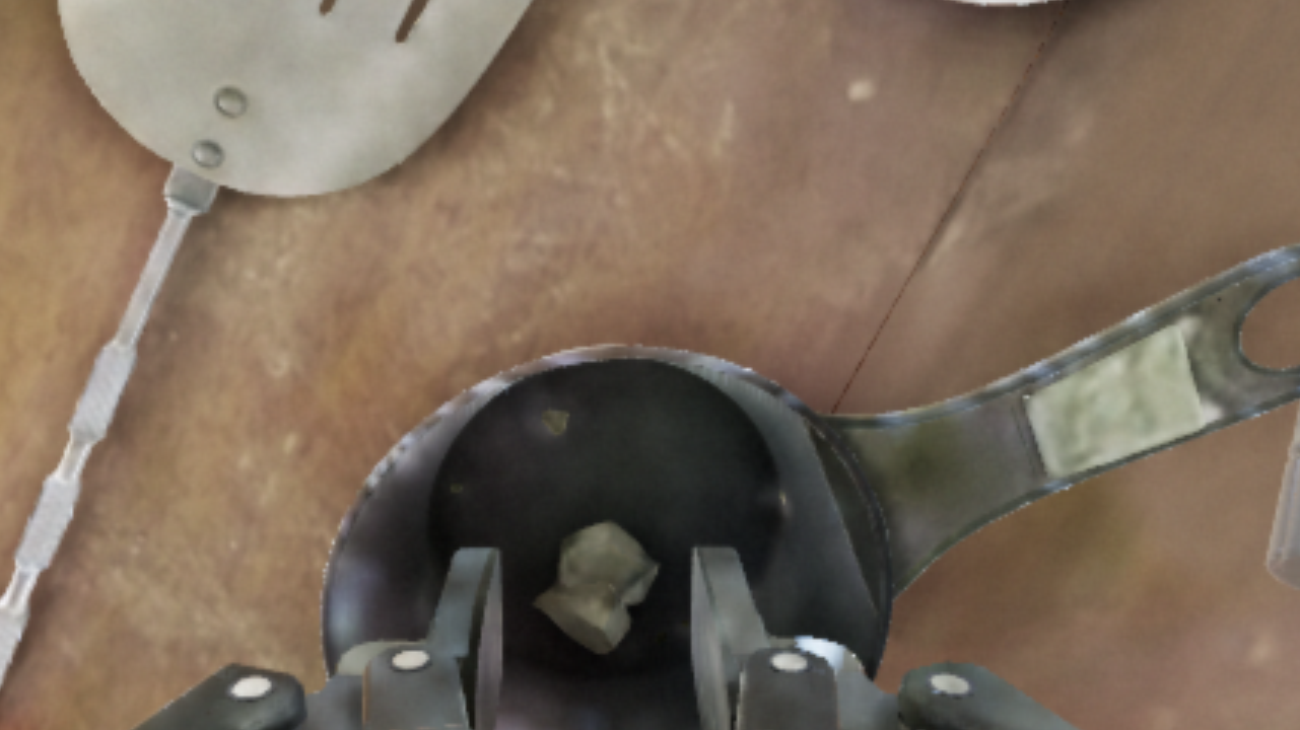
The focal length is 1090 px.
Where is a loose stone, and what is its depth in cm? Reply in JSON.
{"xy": [610, 558], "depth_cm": 19.4}
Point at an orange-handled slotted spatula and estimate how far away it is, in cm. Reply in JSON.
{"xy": [156, 25], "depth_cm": 17.3}
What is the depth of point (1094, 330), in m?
0.199
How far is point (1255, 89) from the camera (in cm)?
19.1
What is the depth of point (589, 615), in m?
0.191
